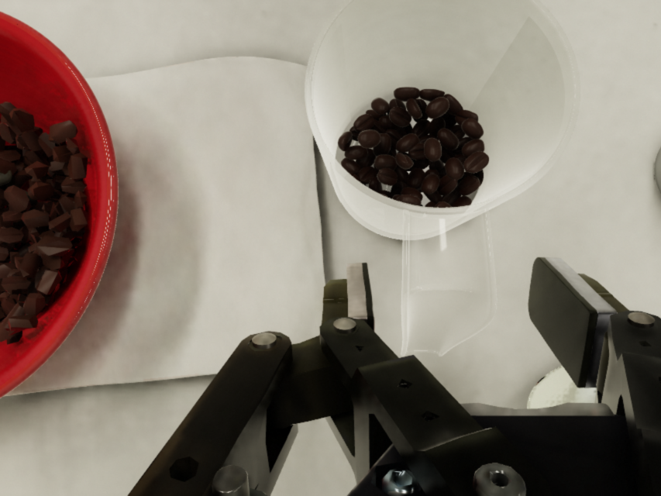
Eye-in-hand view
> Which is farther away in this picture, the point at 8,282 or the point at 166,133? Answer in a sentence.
Of the point at 8,282 and the point at 166,133, the one farther from the camera is the point at 166,133.
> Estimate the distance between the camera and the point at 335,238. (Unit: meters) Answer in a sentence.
The range from the camera to the point at 335,238 is 0.241 metres.
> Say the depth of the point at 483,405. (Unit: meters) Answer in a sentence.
Judging by eye, the point at 483,405 is 0.099 metres from the camera.
